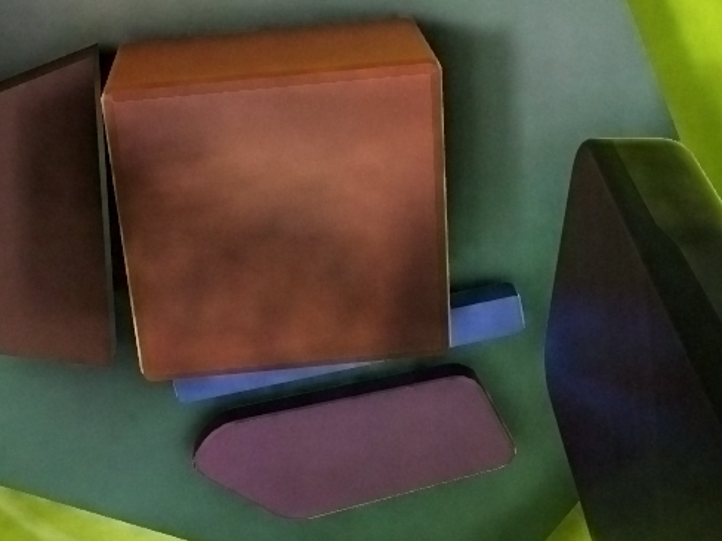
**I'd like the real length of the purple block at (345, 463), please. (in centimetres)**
Around 2.9 cm long.

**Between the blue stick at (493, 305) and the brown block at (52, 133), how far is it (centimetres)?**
I get 4.2 cm.

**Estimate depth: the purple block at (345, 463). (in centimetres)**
Somewhere near 10.7 cm.

